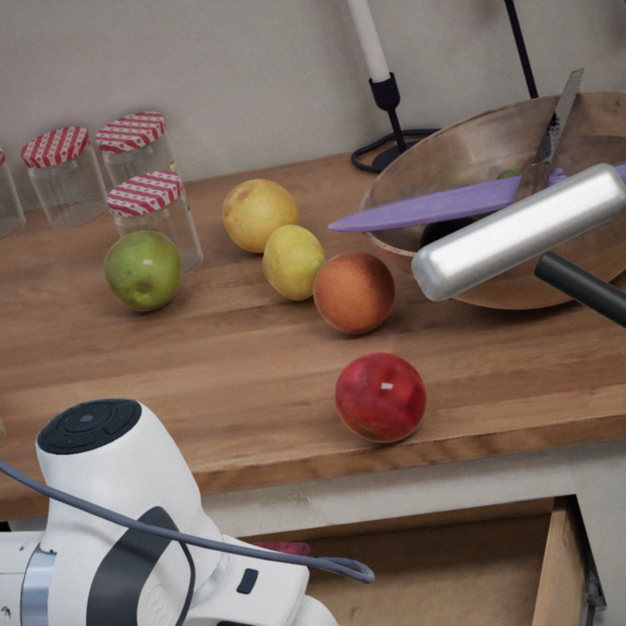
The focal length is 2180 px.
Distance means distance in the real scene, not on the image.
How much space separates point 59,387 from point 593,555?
22.69 inches

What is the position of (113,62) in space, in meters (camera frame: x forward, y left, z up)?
(2.516, 0.230, 0.289)

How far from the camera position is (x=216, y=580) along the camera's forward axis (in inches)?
56.11

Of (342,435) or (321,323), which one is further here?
(321,323)

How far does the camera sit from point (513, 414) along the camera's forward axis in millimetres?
1871

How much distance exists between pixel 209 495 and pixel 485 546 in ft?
0.92

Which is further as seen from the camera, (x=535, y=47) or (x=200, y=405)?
(x=535, y=47)

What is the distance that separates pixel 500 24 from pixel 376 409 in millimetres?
701

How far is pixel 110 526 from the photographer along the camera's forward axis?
1331 mm

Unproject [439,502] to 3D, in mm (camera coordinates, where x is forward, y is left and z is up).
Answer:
(1928, -112, -167)

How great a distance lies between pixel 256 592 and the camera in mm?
1424

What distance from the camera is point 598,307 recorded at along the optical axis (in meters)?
1.11

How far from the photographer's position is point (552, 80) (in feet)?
7.93

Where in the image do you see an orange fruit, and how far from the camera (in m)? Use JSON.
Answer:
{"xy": [360, 302], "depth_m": 2.044}

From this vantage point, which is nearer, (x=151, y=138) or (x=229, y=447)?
(x=229, y=447)

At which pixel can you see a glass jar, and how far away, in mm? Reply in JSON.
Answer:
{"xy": [77, 184], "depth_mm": 2513}

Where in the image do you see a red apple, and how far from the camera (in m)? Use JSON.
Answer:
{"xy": [365, 404], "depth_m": 1.842}

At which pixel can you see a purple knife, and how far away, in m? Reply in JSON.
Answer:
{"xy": [389, 214], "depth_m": 2.029}

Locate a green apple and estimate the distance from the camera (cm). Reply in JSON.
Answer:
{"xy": [145, 269], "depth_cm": 222.6}

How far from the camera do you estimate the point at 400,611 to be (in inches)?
79.44

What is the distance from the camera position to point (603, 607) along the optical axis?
1948mm

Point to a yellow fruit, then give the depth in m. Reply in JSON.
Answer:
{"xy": [272, 211], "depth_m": 2.278}

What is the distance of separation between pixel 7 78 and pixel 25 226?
17.6cm
